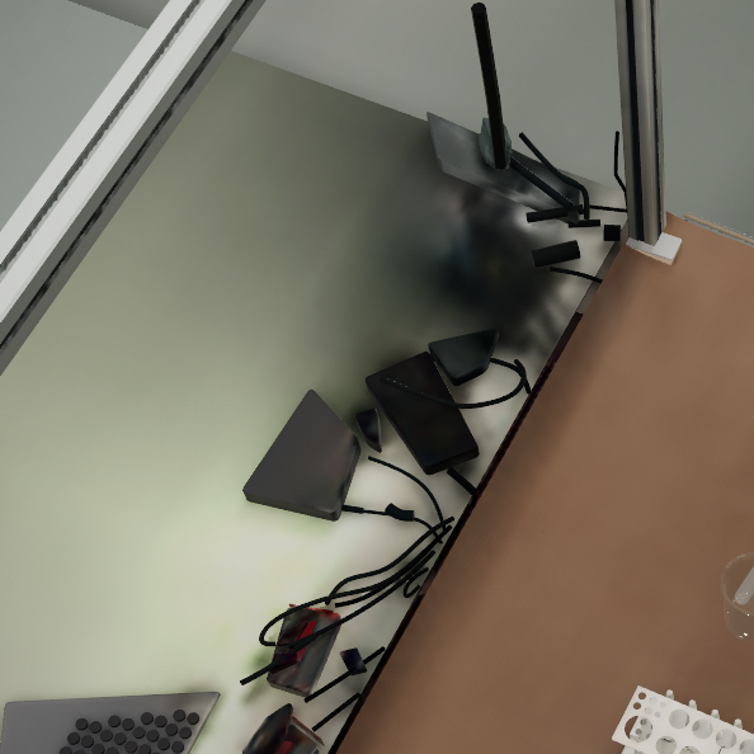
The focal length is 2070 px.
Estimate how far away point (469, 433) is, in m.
2.58
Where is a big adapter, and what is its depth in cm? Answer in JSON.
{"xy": [439, 437], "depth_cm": 257.6}
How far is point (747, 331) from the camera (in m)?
2.67
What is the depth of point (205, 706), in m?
2.43
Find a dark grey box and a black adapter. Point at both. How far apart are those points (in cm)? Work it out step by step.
Dark grey box: at (310, 481), depth ≈ 255.2 cm
Black adapter: at (465, 361), depth ≈ 263.2 cm
Difference in the image plane ≈ 23.8 cm
Depth difference = 263.2 − 255.2 = 8.0 cm
Total distance = √(difference in the image plane² + depth difference²) = √(23.8² + 8.0²) = 25.1 cm
